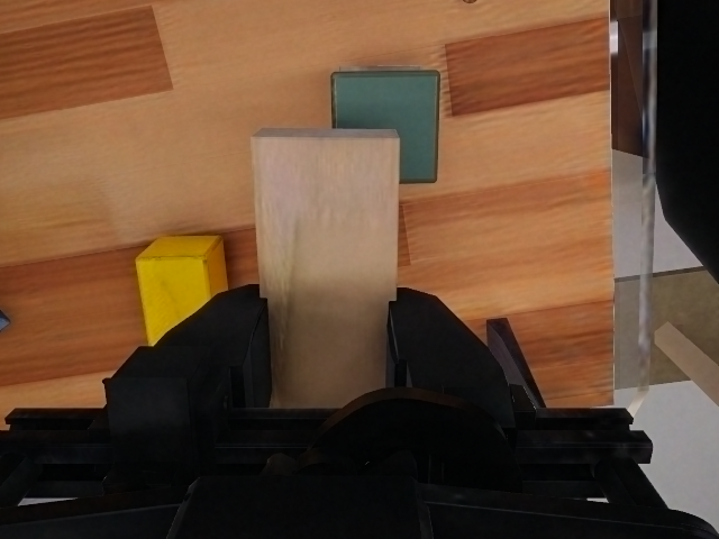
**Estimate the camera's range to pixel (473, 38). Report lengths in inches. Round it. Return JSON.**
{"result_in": 9}

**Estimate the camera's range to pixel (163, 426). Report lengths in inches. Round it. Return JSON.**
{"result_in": 3}

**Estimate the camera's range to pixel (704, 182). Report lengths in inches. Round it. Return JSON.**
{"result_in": 18}

